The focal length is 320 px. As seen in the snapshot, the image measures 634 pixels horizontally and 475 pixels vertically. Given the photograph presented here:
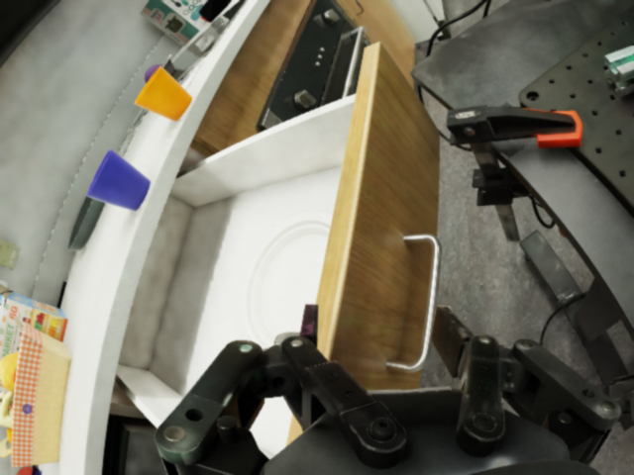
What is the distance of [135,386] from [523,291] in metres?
0.971

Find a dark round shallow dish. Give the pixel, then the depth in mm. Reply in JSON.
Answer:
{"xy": [86, 217], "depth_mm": 623}

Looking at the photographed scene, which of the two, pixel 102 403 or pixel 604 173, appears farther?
pixel 102 403

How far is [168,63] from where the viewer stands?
2.550 feet

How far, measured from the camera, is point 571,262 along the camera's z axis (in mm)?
730

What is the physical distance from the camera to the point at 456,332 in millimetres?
131

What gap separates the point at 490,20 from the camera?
27.8 centimetres

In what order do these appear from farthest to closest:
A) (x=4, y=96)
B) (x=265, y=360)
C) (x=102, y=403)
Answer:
1. (x=4, y=96)
2. (x=102, y=403)
3. (x=265, y=360)

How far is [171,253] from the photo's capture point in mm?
623

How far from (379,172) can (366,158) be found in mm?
20

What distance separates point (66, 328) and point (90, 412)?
368 mm

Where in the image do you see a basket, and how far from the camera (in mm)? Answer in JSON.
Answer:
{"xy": [44, 363], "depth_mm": 386}

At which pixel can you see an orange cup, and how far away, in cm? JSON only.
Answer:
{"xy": [176, 101], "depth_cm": 44.8}

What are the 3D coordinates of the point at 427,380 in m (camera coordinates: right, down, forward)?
(0.338, 0.438, 0.883)

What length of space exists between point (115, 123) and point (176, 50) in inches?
16.44

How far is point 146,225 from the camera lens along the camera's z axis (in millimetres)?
399

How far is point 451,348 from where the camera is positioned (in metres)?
0.134

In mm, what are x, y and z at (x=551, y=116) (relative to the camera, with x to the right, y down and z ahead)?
(165, -85, 174)

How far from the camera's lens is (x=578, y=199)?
0.566ft

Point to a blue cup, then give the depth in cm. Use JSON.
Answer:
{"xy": [120, 184], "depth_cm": 37.7}

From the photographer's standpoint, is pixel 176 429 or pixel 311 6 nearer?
pixel 176 429
